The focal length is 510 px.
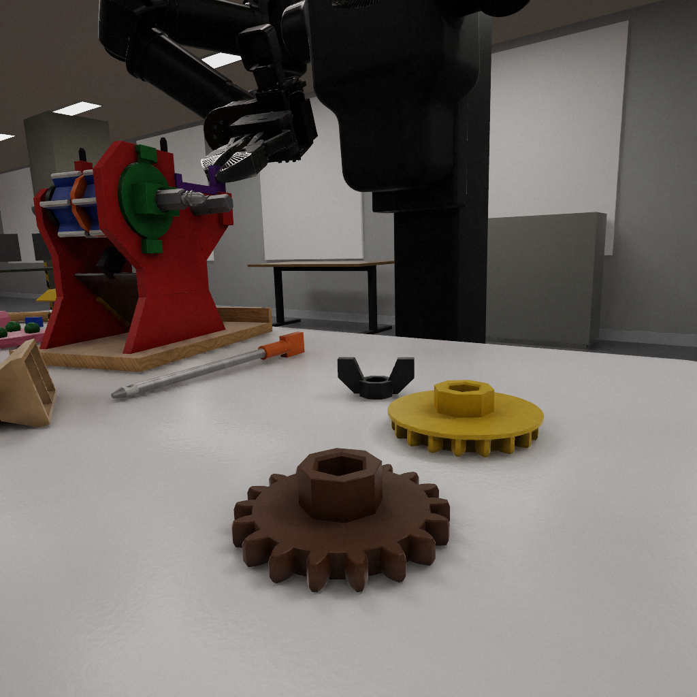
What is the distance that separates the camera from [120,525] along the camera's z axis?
0.673 ft

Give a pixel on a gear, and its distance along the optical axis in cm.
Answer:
(339,502), 18.2 cm

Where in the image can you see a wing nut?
[401, 369]

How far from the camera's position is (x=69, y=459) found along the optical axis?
0.28 metres

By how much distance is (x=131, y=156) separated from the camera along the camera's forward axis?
1.597 ft

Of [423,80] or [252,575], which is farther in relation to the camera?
[423,80]

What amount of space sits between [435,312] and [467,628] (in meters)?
0.96

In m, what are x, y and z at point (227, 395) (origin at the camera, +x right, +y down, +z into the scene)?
(-0.093, 0.036, 0.392)

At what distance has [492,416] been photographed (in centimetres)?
28.5

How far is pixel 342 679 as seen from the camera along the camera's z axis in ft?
0.42

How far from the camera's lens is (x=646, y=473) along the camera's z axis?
0.24m

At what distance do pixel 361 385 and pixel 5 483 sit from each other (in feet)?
0.72

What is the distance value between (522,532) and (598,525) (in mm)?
31

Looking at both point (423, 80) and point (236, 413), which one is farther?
point (423, 80)

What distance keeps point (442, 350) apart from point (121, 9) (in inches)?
26.63

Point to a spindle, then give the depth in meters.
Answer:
[294, 346], 0.535 meters

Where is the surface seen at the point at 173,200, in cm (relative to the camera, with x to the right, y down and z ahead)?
(-16.5, -14.0, 48.6)

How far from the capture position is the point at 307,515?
18.8cm

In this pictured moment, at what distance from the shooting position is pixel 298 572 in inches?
6.67

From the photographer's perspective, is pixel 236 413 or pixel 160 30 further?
pixel 160 30
